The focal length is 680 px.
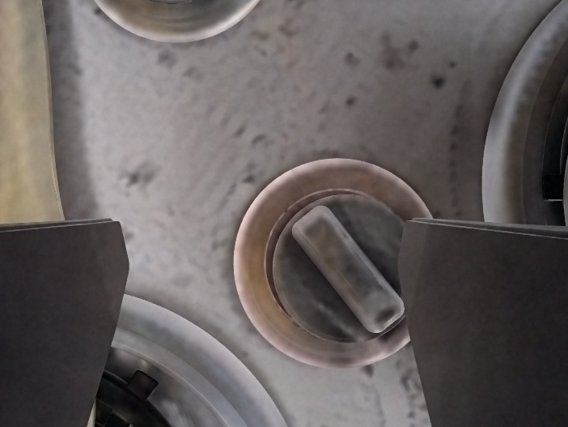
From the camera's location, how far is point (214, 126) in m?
0.18

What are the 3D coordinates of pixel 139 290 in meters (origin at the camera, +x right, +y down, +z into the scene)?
(-0.038, 0.020, 0.179)

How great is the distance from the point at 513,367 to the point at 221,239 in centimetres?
11.9

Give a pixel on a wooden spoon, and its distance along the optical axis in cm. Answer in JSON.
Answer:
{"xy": [31, 175], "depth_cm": 16.0}

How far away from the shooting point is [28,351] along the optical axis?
78 millimetres

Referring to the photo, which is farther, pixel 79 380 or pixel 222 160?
pixel 222 160

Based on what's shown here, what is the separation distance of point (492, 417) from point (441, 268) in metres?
0.02

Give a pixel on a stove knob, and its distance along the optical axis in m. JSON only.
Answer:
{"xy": [342, 274], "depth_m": 0.156}

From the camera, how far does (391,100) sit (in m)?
0.18

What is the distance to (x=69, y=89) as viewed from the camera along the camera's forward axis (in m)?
0.18

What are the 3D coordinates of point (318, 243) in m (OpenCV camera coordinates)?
(0.008, 0.007, 0.158)

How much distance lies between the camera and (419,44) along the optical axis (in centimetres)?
18.0

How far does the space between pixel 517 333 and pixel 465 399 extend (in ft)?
0.07

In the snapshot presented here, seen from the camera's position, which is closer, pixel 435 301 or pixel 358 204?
pixel 435 301

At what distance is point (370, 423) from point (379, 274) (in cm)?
4.2

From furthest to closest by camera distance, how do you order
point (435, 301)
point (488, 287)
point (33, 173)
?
point (33, 173) → point (435, 301) → point (488, 287)

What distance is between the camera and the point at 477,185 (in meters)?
0.18

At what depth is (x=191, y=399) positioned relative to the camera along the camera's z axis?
0.555ft

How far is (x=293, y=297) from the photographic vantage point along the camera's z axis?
0.17 metres
